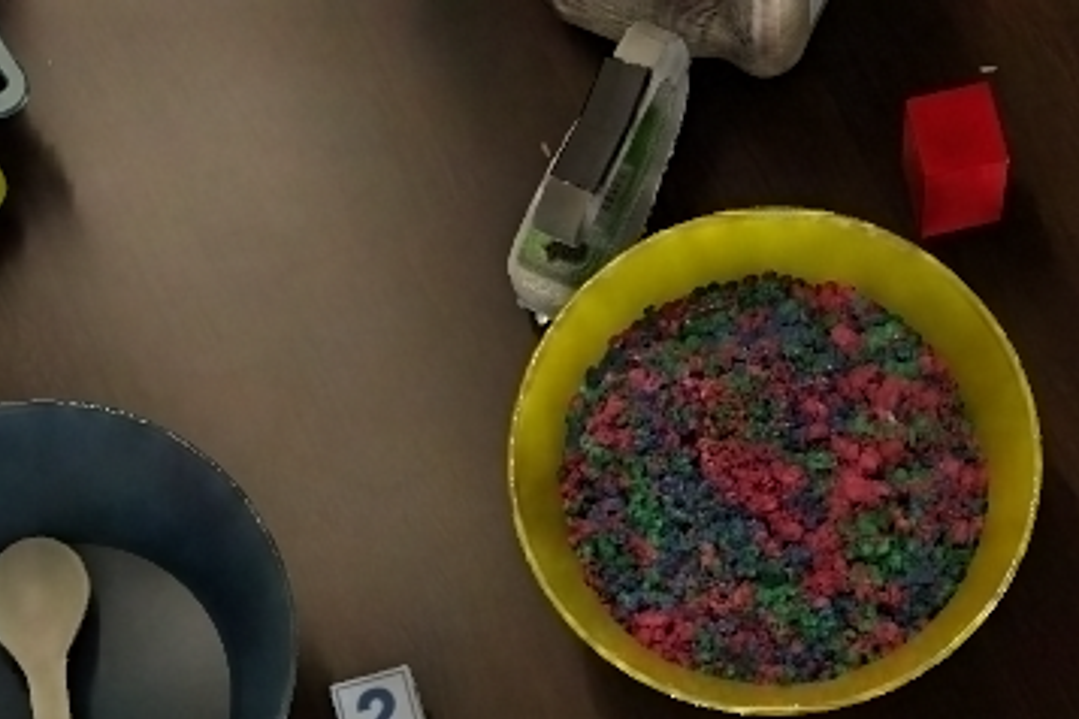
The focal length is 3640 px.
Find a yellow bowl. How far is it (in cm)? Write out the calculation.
Position in the image: (778, 237)
Edge pixels: (591, 278), (959, 646)
Size in pixels = √((959 - 591)² + (646 - 278)²) = 520 px
Real size ≈ 17.5 cm
Distance from the camera = focal length · real size / size in pixels = 3640 · 17.5 / 520 = 122.5 cm
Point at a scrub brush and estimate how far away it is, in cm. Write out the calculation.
Position in the image: (615, 149)
Edge pixels: (538, 320), (677, 36)
Size in pixels = √((677 - 538)² + (320 - 36)²) = 316 px
Real size ≈ 10.8 cm
Distance from the camera = focal length · real size / size in pixels = 3640 · 10.8 / 316 = 124.4 cm
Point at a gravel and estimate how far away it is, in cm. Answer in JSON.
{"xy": [651, 617], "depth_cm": 121.5}
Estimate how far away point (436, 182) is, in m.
1.29
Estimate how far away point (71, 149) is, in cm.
130.0
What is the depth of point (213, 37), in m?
1.31
